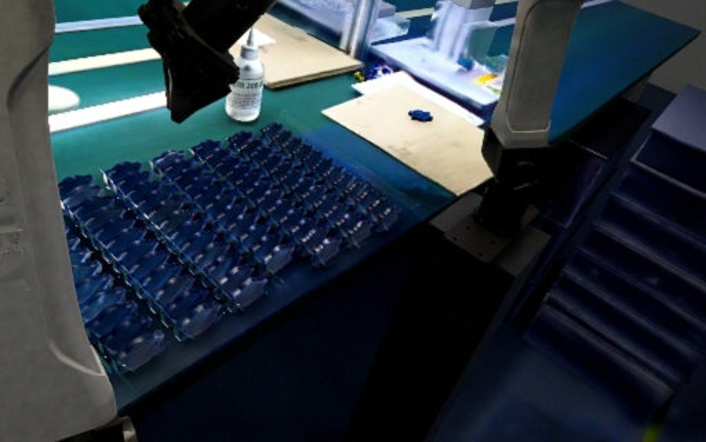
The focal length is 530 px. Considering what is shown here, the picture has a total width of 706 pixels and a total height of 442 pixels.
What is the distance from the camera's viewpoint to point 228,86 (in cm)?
57.3

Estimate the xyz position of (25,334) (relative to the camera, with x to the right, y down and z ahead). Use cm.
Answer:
(-13.9, 4.8, 22.3)

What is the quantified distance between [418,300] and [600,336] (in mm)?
987

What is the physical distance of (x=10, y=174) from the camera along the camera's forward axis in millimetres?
211

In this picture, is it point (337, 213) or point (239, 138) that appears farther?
point (239, 138)

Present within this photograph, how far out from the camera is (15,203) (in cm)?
21.4

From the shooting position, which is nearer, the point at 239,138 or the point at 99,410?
the point at 99,410

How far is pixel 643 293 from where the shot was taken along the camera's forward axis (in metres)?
1.419

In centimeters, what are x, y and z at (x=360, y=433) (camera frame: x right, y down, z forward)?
(1.5, 41.2, 102.2)

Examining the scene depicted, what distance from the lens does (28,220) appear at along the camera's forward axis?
0.218 m

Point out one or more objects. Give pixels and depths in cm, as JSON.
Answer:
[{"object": "clear plastic tray", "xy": [170, 355], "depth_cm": 44.5}, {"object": "beige cardboard sheet", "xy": [459, 155], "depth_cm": 91.1}]

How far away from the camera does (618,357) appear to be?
1.529m

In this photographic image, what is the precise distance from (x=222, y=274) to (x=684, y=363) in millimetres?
1392

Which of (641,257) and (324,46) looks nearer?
(324,46)

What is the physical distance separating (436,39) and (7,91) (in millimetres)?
1212

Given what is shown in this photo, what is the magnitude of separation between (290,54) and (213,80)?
0.575 meters

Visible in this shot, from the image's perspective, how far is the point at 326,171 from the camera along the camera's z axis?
719mm

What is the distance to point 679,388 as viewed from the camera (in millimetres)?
1450
